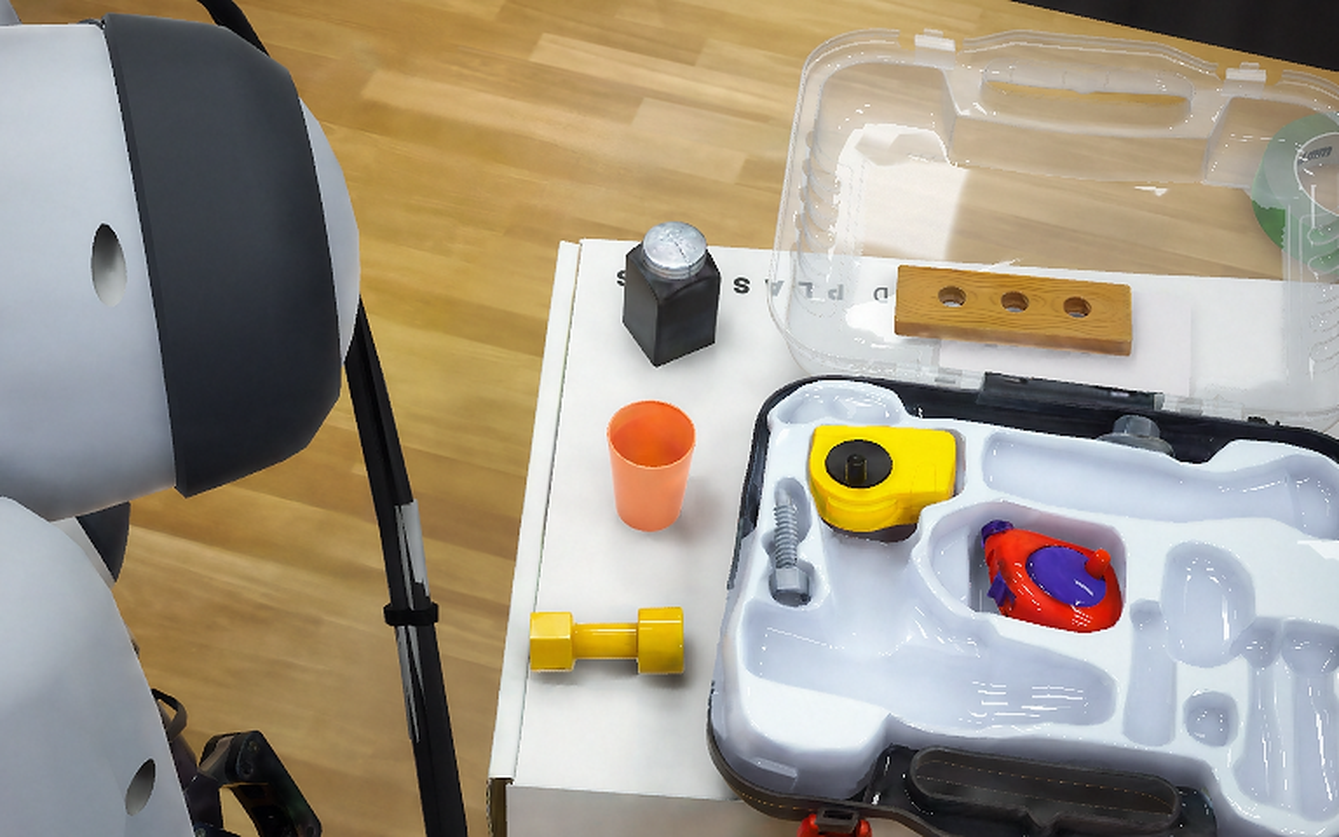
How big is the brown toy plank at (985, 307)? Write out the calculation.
Physical size ≈ 11.4 cm
Endpoints: (896, 299), (1131, 320)
Apparent size = √((1131 − 896)² + (320 − 299)²) = 236 px
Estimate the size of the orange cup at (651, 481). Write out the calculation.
Physical size ≈ 6.2 cm
Endpoints: (651, 399), (651, 531)
Apparent size = 531 − 399 = 132 px
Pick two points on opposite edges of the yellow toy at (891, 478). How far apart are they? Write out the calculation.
Physical size ≈ 6.5 cm
Endpoints: (808, 478), (954, 478)
Apparent size = 954 − 808 = 146 px
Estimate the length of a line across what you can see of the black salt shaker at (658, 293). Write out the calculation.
Physical size ≈ 4.7 cm
Endpoints: (624, 292), (719, 297)
Apparent size = √((719 − 624)² + (297 − 292)²) = 95 px
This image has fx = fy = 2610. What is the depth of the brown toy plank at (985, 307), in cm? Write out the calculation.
Depth = focal length × physical size ÷ apparent size = 2610 × 11.4 ÷ 236 = 126.1 cm
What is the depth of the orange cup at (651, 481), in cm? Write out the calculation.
Depth = focal length × physical size ÷ apparent size = 2610 × 6.2 ÷ 132 = 122.6 cm
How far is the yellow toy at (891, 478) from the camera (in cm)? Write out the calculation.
Depth = focal length × physical size ÷ apparent size = 2610 × 6.5 ÷ 146 = 116.2 cm
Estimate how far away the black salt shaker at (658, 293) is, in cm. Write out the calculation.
Depth = focal length × physical size ÷ apparent size = 2610 × 4.7 ÷ 95 = 129.1 cm
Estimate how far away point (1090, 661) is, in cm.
109.7
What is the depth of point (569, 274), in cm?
130.3
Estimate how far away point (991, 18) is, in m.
1.603
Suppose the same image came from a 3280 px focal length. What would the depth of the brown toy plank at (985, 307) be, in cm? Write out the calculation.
Depth = focal length × physical size ÷ apparent size = 3280 × 11.4 ÷ 236 = 158.4 cm
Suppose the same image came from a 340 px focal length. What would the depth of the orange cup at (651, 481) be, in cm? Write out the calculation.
Depth = focal length × physical size ÷ apparent size = 340 × 6.2 ÷ 132 = 16.0 cm
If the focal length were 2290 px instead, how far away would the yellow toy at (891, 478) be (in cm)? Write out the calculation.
Depth = focal length × physical size ÷ apparent size = 2290 × 6.5 ÷ 146 = 102.0 cm
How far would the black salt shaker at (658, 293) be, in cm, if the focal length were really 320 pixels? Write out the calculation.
Depth = focal length × physical size ÷ apparent size = 320 × 4.7 ÷ 95 = 15.8 cm
